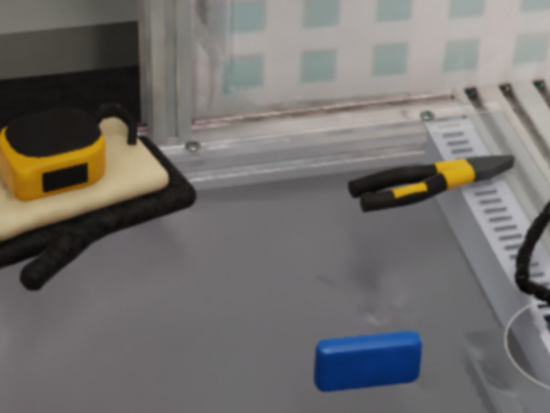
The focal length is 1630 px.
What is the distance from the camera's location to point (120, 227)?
114.8cm

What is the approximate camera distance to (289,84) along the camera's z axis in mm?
1282

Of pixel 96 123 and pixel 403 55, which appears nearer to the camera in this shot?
pixel 96 123

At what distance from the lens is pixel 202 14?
1.225m

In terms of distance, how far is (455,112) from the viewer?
1296mm

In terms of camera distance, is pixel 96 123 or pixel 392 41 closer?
pixel 96 123

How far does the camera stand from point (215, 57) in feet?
4.103

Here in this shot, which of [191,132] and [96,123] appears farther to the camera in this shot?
[191,132]

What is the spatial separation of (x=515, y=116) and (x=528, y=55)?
0.196ft

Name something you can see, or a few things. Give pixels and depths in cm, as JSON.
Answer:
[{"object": "black glove", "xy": [53, 238], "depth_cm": 112.2}, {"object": "tape measure", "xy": [33, 156], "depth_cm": 111.8}, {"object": "blue rounded block", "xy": [334, 354], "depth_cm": 100.8}, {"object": "pliers", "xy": [464, 170], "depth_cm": 120.1}]

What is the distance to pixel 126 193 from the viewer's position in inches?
45.18

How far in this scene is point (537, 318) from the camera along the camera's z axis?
1.094m

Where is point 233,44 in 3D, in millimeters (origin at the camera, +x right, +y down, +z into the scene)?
(-31, -124, 1248)

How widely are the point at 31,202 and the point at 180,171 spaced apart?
12.0 centimetres

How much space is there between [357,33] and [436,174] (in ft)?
0.465

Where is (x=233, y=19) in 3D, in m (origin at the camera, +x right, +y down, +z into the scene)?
(-0.031, -0.142, 1.234)

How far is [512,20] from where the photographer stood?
1.295 m

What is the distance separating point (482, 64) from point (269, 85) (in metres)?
0.178
